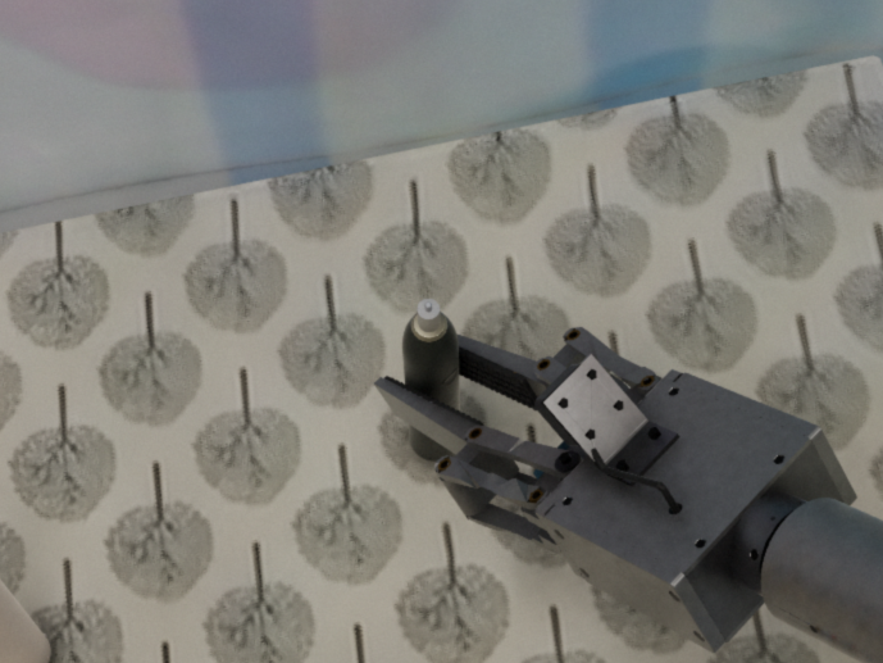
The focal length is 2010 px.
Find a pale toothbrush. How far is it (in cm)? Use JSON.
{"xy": [26, 643], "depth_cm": 88.7}
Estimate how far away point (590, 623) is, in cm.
92.6
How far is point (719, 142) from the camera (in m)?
1.022
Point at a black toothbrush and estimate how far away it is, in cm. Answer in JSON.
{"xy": [433, 341], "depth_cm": 83.3}
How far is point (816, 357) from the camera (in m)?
0.974
